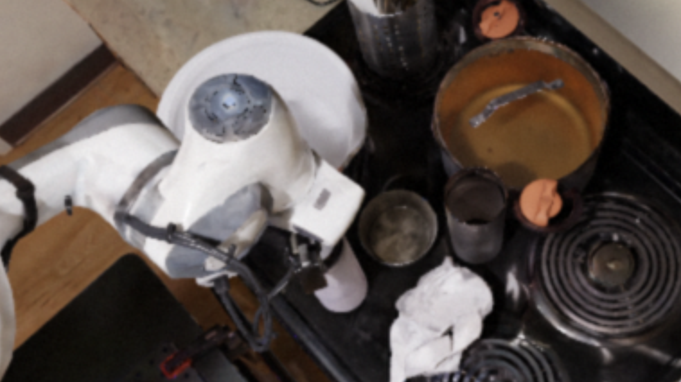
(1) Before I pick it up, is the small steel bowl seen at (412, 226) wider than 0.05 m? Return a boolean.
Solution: true
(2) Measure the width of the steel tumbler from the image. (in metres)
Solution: ~0.07 m
